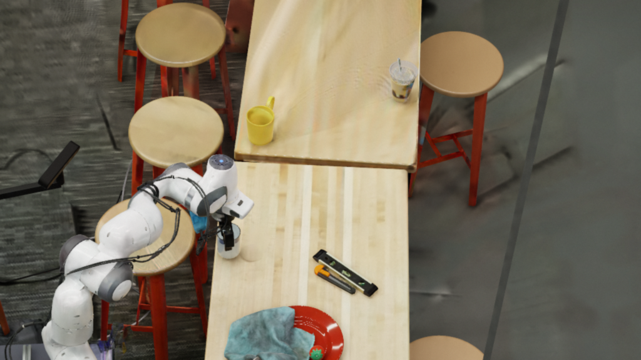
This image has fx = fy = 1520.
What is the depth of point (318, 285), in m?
4.575
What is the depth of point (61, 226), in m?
5.918
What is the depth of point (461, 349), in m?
4.824
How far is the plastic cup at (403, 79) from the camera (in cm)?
510.3
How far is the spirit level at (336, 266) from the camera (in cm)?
486.4
